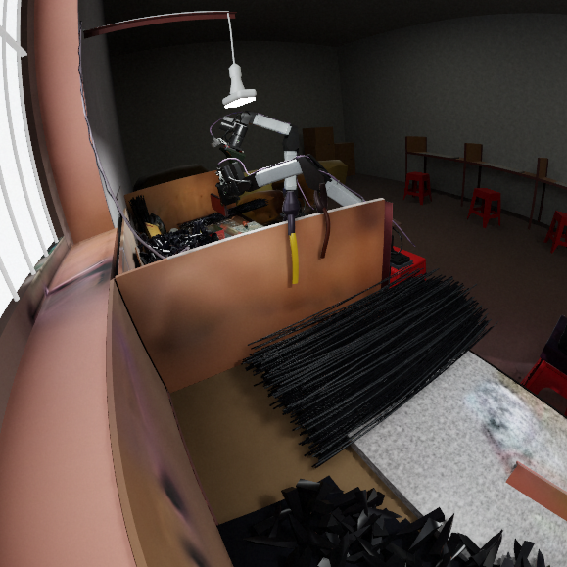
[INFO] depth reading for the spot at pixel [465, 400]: 454 mm
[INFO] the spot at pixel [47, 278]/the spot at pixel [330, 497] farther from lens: the spot at pixel [47, 278]
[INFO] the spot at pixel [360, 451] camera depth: 417 mm
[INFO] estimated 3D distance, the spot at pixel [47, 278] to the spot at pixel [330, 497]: 659 mm
